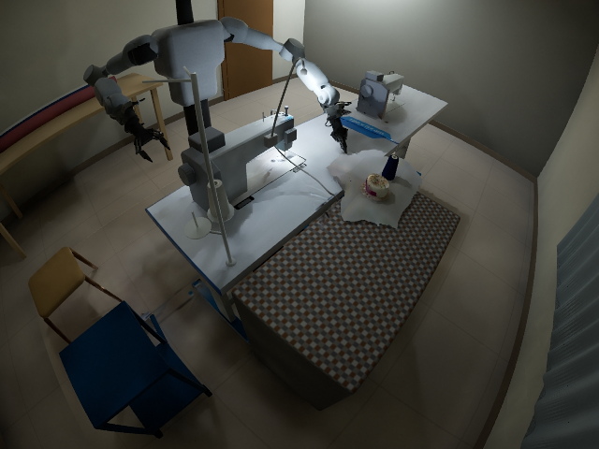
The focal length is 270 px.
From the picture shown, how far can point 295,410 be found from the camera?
1.152 meters

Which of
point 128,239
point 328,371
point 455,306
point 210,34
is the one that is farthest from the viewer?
point 128,239

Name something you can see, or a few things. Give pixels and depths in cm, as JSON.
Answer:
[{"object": "thread stand", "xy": [200, 226], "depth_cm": 73.6}, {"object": "handwheel", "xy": [186, 171], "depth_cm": 82.3}, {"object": "sewing machine", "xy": [372, 106], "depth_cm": 155.5}, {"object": "white fabric sheet", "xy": [353, 175], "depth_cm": 114.5}, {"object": "tan stool", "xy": [51, 286], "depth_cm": 101.8}, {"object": "cream hat-shaped pincushion", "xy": [378, 188], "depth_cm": 100.7}]

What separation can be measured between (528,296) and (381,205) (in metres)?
1.647

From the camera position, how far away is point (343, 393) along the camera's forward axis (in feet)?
2.089

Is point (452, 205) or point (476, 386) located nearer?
point (476, 386)

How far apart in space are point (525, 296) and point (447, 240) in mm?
1450

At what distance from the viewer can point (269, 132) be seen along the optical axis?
994 mm

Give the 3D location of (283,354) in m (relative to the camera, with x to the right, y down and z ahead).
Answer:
(-0.052, 0.413, 0.802)

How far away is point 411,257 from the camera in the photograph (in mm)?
897

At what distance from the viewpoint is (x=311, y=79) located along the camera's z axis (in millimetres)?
1151

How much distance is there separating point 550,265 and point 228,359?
2302 millimetres

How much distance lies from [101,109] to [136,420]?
7.098 ft

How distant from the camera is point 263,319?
73.1 cm

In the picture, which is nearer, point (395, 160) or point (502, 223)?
point (395, 160)

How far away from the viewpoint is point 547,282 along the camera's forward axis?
1.343 metres

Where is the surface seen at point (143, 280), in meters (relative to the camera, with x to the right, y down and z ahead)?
(-1.043, 0.373, 1.599)

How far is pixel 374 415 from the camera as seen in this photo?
1.129 m
